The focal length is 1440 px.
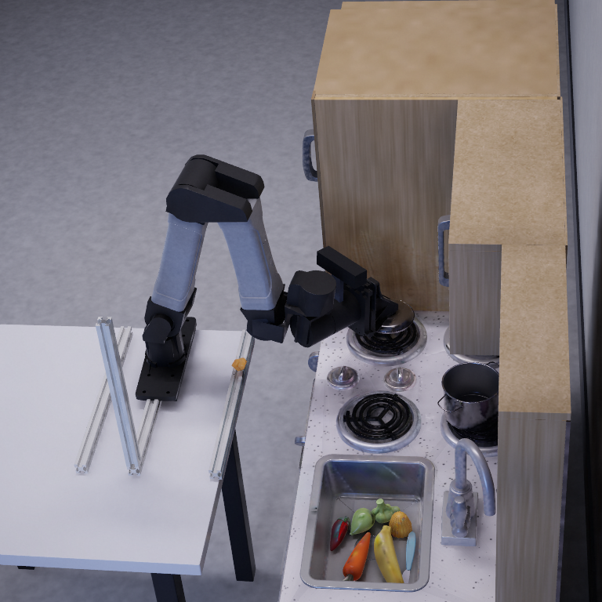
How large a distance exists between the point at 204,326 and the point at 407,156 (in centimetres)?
125.3

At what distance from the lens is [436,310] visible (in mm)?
2512

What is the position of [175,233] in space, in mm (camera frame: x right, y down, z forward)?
(-193, -103, 2214)

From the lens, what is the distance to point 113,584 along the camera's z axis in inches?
113.19

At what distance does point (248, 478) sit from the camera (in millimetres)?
3068

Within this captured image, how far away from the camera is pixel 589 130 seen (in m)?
3.127

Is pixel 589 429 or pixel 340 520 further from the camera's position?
pixel 589 429

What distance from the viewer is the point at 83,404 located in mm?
2391

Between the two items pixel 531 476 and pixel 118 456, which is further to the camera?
pixel 118 456

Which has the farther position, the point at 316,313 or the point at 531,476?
the point at 316,313

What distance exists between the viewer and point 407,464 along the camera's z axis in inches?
88.11

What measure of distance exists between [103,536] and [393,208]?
0.710m

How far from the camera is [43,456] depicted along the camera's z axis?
7.562 feet

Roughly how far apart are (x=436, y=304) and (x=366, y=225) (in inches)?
8.05

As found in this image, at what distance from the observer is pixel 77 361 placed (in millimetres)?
2475

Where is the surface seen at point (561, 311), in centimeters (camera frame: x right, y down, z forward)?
(33.1, 1.3, 183.2)

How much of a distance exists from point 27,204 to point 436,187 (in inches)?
72.44
